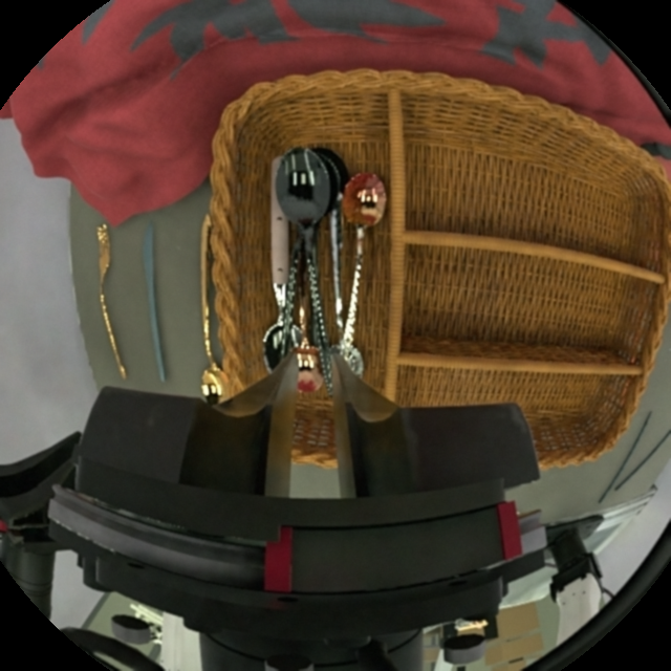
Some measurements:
(1) Can you tell how far the brown wicker divided basket at (x=598, y=361) is from the camera?
1) 2.0 in
2) 4.5 in
3) 3.0 in
4) 6.8 in
Solution: 4
(2) What is the depth value of pixel (x=481, y=170)?
1) 4.8 in
2) 6.8 in
3) 3.4 in
4) 9.7 in
Solution: 2
(3) Tell me how far it is between the brown wicker divided basket at (x=598, y=361) and the gold spoon at (x=214, y=389).
1) 15.4 in
2) 26.3 in
Solution: 1
(4) Depth estimate for the silver spoon at (x=338, y=275), please.
1) 8.0 in
2) 4.6 in
Solution: 1
(5) Tell me how far into the scene pixel (x=418, y=169) sits, measured from the camera.
1) 30.8 in
2) 7.1 in
3) 18.9 in
4) 11.6 in
Solution: 2
